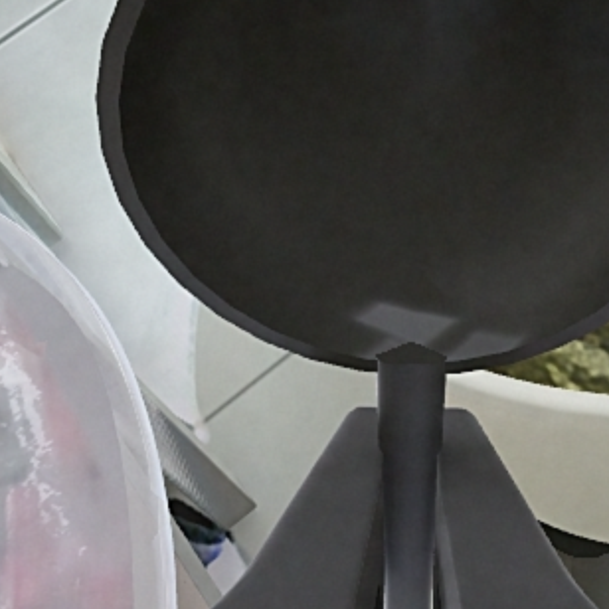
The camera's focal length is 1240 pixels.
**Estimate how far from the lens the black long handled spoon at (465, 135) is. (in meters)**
0.087

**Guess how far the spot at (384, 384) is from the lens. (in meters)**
0.094

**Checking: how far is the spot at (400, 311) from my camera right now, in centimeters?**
9.4

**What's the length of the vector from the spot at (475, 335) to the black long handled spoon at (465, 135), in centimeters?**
1.5

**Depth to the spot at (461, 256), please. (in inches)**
3.6

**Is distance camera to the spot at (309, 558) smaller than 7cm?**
no

